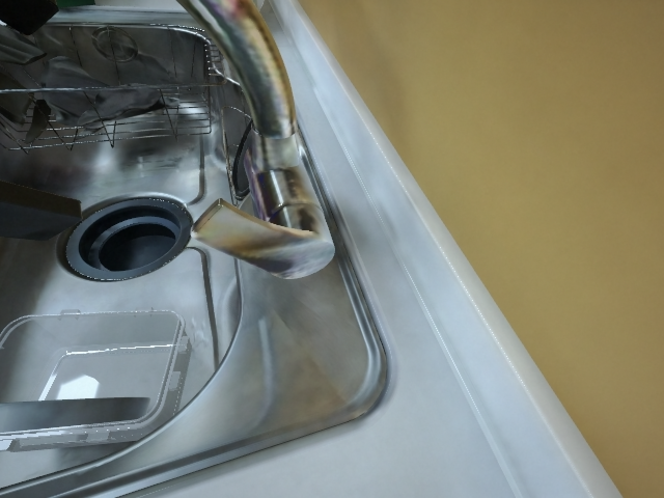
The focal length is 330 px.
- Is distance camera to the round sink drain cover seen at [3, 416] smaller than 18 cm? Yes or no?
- no
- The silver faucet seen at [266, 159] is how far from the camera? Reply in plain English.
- The depth of the silver faucet seen at [266, 159] is 25.2 cm.
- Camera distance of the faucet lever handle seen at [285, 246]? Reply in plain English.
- The image puts the faucet lever handle seen at [285, 246] at a depth of 20.1 cm.
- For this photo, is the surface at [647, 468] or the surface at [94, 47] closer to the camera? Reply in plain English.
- In this photo, of the surface at [647, 468] and the surface at [94, 47], the one closer to the camera is the surface at [647, 468].
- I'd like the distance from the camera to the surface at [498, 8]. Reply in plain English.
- The camera is separated from the surface at [498, 8] by 17.4 cm.
